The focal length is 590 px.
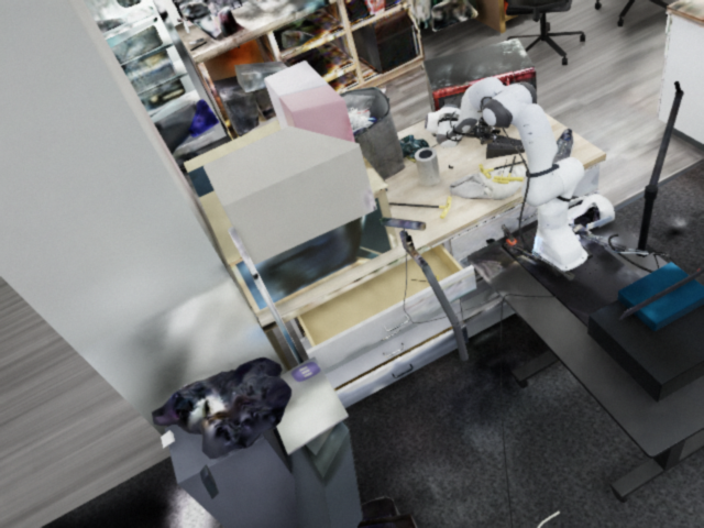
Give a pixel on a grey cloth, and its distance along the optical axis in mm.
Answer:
[465,183], 2652 mm

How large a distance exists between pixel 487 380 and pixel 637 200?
151.1cm

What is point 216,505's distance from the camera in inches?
91.43

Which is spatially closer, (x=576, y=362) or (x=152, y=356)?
(x=576, y=362)

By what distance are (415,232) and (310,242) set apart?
49.9 cm

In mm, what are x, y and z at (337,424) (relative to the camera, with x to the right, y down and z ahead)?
(-54, 580, 2142)

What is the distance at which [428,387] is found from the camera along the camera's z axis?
3031 mm

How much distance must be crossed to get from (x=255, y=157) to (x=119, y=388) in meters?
1.050

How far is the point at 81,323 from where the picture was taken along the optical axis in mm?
2053

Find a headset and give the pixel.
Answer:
(592,208)

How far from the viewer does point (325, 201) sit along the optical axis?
211.4 cm

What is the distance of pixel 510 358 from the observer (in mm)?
3030

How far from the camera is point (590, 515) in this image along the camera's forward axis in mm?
2444

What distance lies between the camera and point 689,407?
1.893 meters

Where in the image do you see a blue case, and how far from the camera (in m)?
(681, 295), 1.987 m

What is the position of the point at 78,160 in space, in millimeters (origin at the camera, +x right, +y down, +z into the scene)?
(-792, -301, 1713)

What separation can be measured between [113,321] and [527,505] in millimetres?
1848

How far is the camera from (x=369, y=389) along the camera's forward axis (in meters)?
2.925

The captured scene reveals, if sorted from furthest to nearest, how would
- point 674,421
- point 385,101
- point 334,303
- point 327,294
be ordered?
1. point 385,101
2. point 334,303
3. point 327,294
4. point 674,421

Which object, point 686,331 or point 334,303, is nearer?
point 686,331
